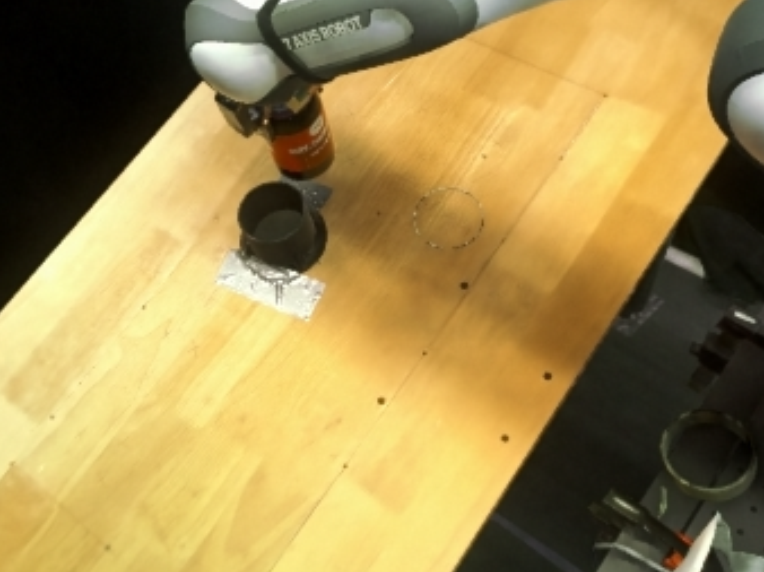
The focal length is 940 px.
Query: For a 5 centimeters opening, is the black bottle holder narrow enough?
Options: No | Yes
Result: No
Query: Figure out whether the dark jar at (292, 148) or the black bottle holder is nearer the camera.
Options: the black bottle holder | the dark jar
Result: the dark jar
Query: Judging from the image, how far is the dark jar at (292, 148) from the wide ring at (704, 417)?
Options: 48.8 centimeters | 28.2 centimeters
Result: 48.8 centimeters
